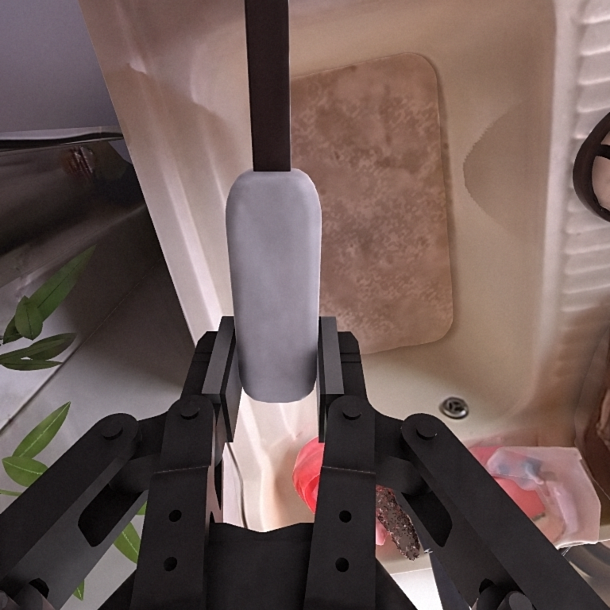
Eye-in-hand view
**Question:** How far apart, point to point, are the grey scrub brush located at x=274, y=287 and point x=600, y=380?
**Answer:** ~42.9 cm.

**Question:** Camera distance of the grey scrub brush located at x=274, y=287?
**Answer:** ~12.6 cm.

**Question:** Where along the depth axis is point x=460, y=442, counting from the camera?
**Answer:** ~10.6 cm.

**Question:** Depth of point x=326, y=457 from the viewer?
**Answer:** ~10.3 cm.

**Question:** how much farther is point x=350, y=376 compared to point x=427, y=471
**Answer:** ~3.0 cm.

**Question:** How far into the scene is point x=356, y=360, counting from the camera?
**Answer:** ~13.6 cm.

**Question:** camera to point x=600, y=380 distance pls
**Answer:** ~42.5 cm.

